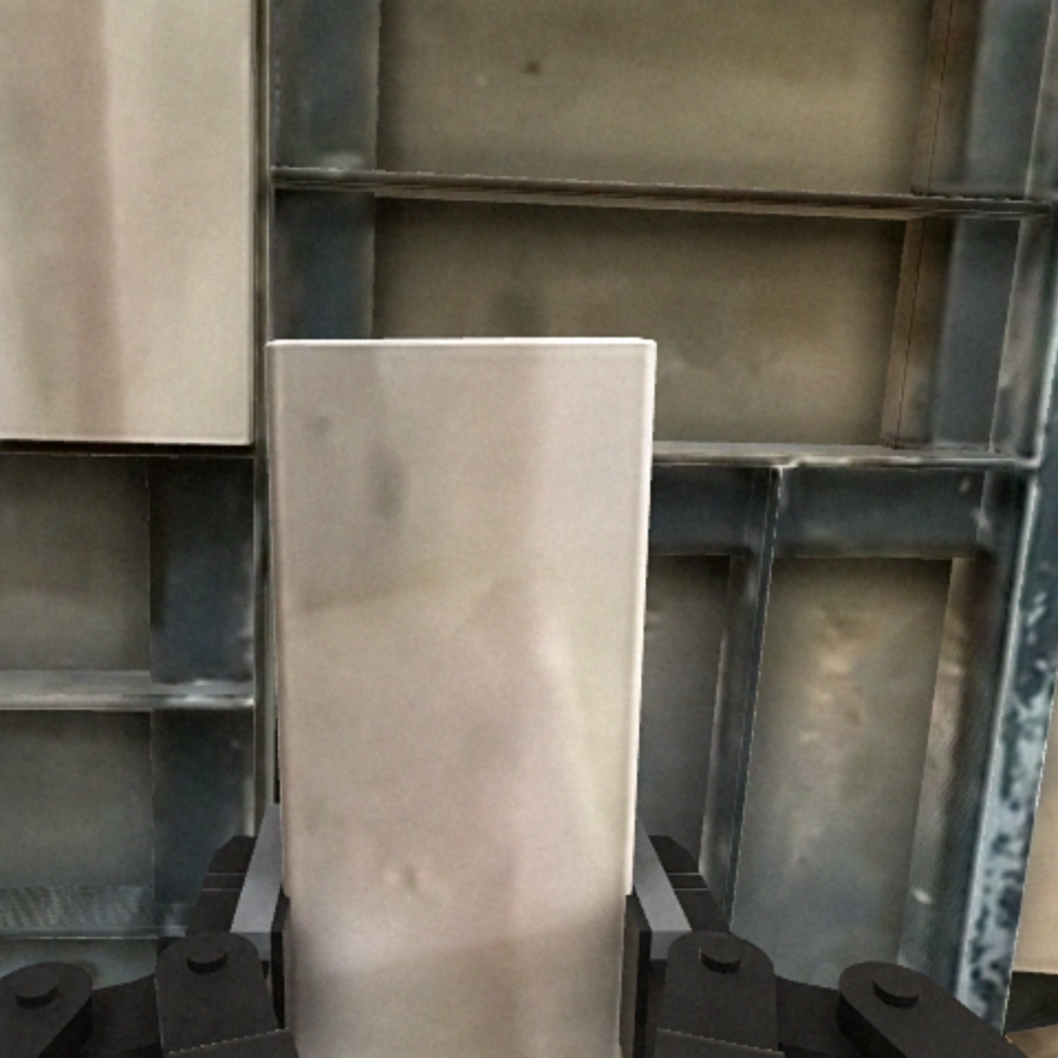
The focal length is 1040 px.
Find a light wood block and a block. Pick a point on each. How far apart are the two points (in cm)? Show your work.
Light wood block: at (508, 847), depth ≈ 13.6 cm
Block: at (164, 177), depth ≈ 17.5 cm
Difference across the image ≈ 11.4 cm
Depth difference = 17.5 − 13.6 = 3.9 cm
Straight-line distance = √(difference across the image² + depth difference²) = √(11.4² + 3.9²) = 12.0 cm
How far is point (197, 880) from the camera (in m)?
0.212
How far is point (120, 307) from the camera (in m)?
0.179
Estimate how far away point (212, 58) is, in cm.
17.2
